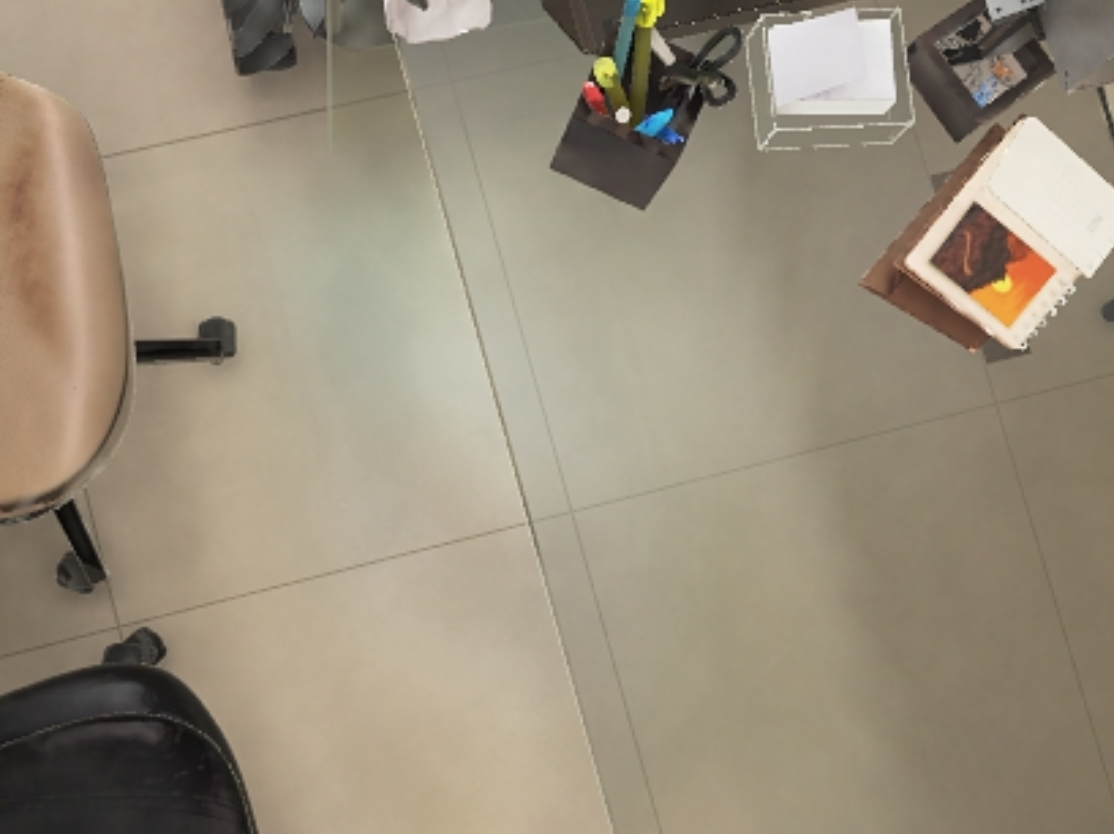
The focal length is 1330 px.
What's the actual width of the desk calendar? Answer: Edge to edge, the desk calendar spans 163mm.
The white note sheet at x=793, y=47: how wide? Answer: The width of the white note sheet is 69mm.
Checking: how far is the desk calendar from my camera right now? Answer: From the viewpoint of this photo, the desk calendar is 965mm away.
